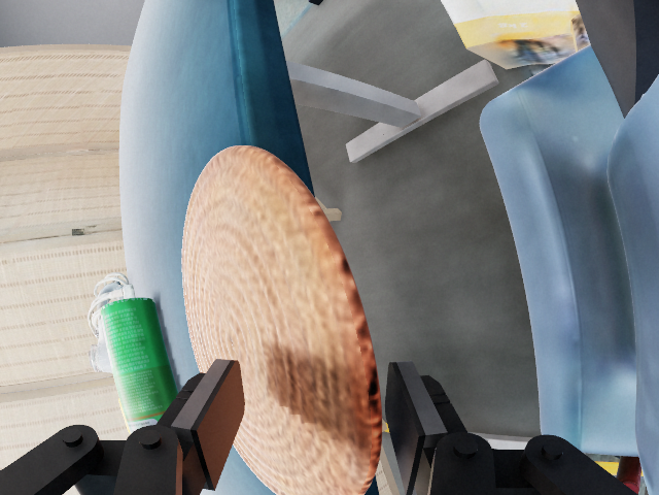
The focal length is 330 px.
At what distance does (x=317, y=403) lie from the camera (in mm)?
83

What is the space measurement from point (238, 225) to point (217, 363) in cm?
4.6

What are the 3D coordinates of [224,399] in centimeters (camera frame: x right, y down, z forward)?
(-2.9, 4.2, 8.1)

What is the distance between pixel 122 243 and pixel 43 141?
641 millimetres

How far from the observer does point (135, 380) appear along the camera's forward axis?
0.846 ft

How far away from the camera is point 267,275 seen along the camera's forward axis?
9.7 centimetres

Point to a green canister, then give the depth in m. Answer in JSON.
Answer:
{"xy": [138, 392], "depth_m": 0.254}

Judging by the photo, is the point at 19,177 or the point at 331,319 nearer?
the point at 331,319

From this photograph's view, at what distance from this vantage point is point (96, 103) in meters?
0.957

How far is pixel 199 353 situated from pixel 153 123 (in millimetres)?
223

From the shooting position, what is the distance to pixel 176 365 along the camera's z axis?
0.279 metres

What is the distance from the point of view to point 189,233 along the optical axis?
6.27 inches

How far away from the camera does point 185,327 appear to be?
21.8 cm

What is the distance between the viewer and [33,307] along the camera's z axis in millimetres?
617

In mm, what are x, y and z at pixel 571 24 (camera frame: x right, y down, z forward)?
(409, -376, 355)

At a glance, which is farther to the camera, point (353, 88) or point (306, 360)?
point (353, 88)

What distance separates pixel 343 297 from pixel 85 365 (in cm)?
107.8

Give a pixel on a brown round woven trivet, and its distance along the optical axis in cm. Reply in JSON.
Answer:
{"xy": [306, 416], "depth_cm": 8.9}

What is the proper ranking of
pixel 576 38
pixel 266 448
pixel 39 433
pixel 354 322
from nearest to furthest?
pixel 354 322 < pixel 266 448 < pixel 576 38 < pixel 39 433
